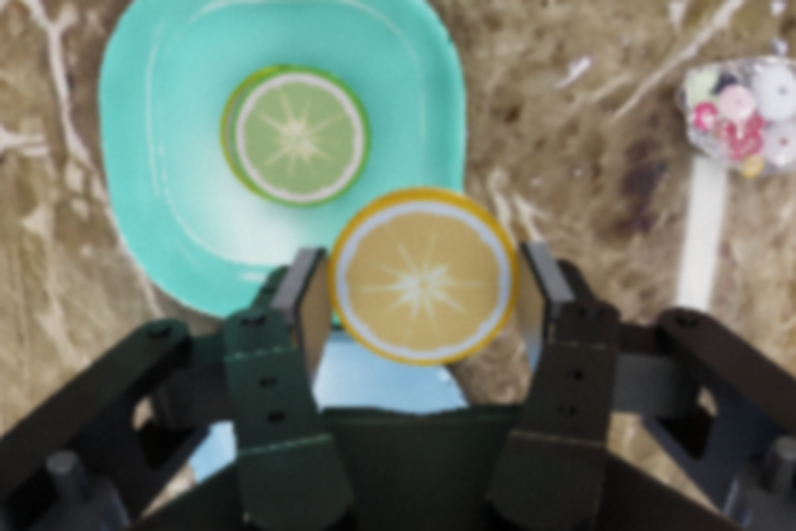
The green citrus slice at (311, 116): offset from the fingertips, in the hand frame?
38mm left, 34mm up, 59mm forward.
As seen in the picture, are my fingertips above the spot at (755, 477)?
Yes.
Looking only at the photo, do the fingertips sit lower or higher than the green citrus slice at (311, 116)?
Lower.
